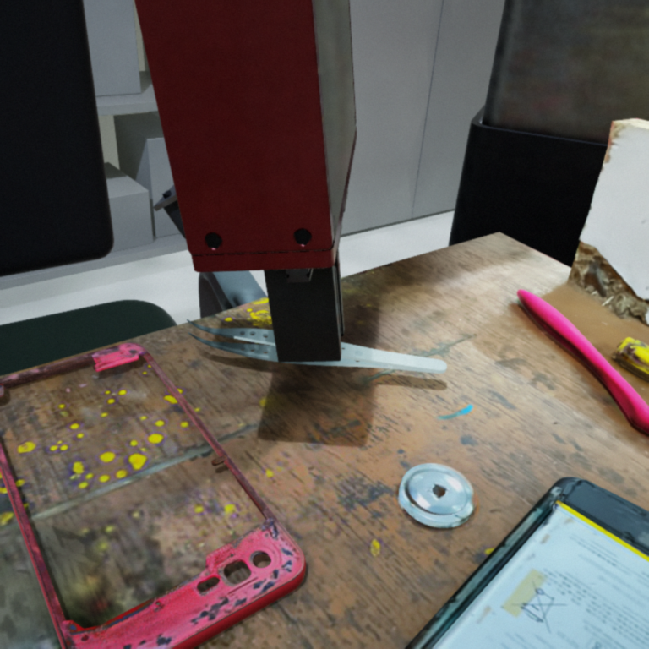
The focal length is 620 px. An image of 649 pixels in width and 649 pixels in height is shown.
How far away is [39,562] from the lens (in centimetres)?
19.6

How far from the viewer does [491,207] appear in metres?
0.581

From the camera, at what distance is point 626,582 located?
202 millimetres

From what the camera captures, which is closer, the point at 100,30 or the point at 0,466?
the point at 0,466

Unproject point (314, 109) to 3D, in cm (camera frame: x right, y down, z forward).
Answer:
(-0.3, -5.6, 16.0)

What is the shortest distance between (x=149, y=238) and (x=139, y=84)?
43.3 centimetres

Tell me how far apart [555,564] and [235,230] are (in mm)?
152

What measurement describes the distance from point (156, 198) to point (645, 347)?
1697mm

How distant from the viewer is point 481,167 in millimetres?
567

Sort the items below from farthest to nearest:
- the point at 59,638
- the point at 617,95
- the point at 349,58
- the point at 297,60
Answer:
the point at 617,95, the point at 349,58, the point at 59,638, the point at 297,60

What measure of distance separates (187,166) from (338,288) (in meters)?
0.120

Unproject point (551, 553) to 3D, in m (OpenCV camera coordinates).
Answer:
(0.077, 0.078, 0.211)

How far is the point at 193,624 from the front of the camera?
18.2 centimetres

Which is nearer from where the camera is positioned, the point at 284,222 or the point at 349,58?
the point at 284,222

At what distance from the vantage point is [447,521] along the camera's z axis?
0.223 m

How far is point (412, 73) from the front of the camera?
6.603 feet

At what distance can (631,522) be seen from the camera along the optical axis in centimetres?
22.4
